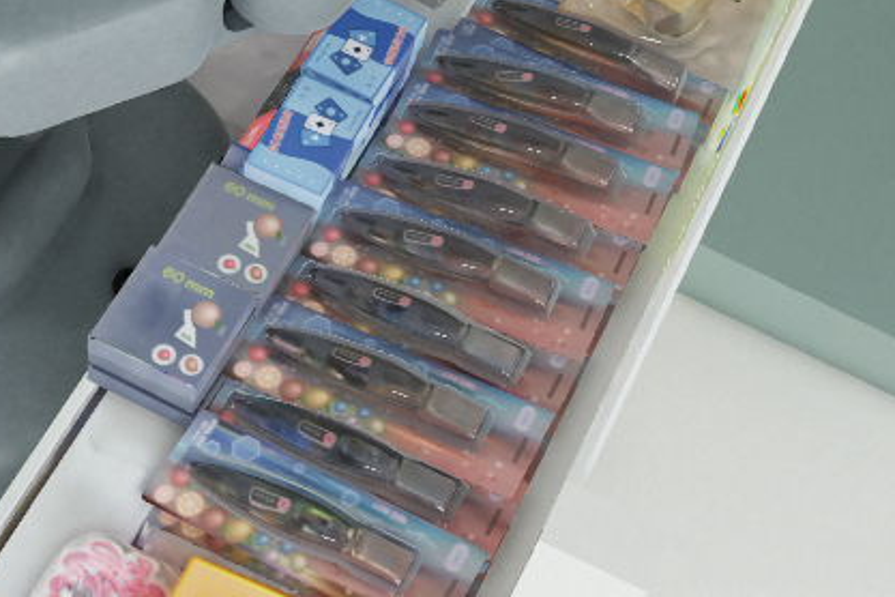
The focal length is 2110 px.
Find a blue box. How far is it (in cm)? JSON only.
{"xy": [310, 112], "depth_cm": 152.1}
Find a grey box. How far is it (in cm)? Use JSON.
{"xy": [174, 398], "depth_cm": 141.4}
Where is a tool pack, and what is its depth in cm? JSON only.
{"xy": [312, 445], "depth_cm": 140.2}
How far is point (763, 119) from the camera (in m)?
1.657
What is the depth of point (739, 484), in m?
1.564
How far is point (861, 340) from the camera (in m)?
1.598
